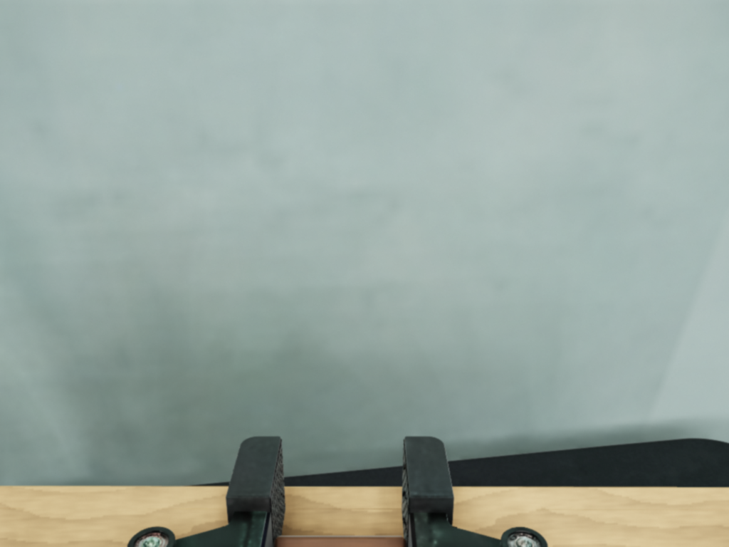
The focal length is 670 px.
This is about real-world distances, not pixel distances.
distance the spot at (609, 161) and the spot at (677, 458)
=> The Euclidean distance from the spot at (609, 161) to the spot at (677, 458) measures 182 millimeters.
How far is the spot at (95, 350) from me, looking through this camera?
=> Relative to the camera, the spot at (95, 350) sits at a depth of 308 millimeters.
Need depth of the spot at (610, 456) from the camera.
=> The picture puts the spot at (610, 456) at a depth of 366 millimeters.
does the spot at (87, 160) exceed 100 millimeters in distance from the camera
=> yes
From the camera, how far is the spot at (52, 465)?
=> Looking through the camera, the spot at (52, 465) is about 351 millimeters away.
